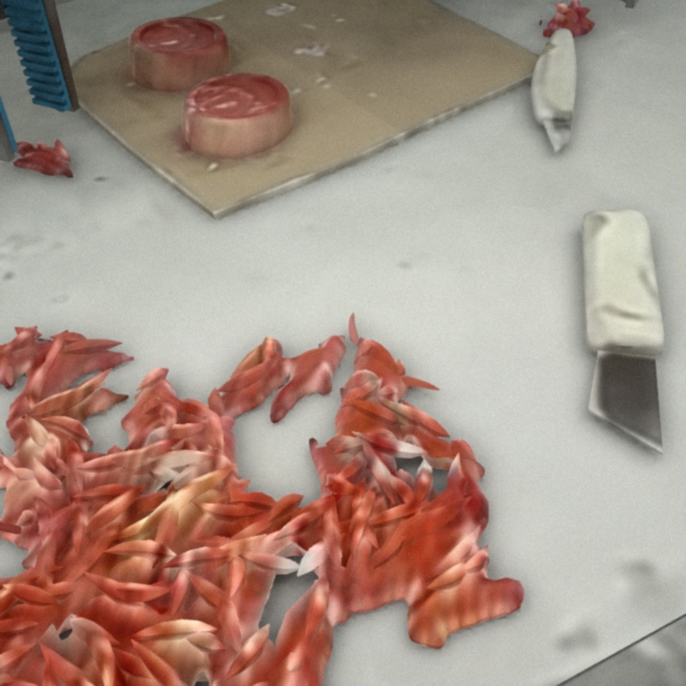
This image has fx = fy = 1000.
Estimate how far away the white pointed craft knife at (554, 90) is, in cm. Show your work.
Actual size: about 1.7 cm
Opposite edges: (530, 88), (575, 93)
Apparent size = sqrt((575 - 530)^2 + (93 - 88)^2) = 45 px
Depth = focal length * actual size / apparent size = 1000 * 1.7 / 45 = 37.8 cm
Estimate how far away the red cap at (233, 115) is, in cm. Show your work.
Actual size: about 4.1 cm
Opposite edges: (182, 115), (292, 115)
Apparent size = 292 - 182 = 110 px
Depth = focal length * actual size / apparent size = 1000 * 4.1 / 110 = 37.3 cm
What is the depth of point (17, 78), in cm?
44.0
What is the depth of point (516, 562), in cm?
24.1
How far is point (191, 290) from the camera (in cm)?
32.4
